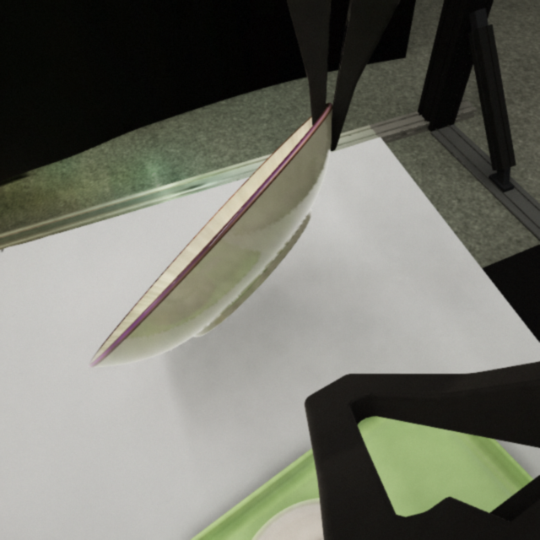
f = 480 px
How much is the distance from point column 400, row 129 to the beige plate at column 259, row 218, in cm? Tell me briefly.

Estimated: 137.8 centimetres.

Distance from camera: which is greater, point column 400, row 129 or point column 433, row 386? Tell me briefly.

It's point column 400, row 129.

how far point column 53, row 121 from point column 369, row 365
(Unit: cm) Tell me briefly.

134.9 centimetres

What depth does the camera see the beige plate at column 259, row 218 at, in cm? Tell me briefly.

18.2 centimetres.

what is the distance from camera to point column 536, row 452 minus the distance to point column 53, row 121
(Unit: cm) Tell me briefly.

Roughly -108.4 centimetres.

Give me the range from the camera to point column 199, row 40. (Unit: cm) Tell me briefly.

It's roughly 144.3 centimetres from the lens.

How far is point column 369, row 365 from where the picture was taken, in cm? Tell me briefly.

The camera is 34.7 centimetres from point column 369, row 365.

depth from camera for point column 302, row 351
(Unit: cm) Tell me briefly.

Depth: 35.7 centimetres.

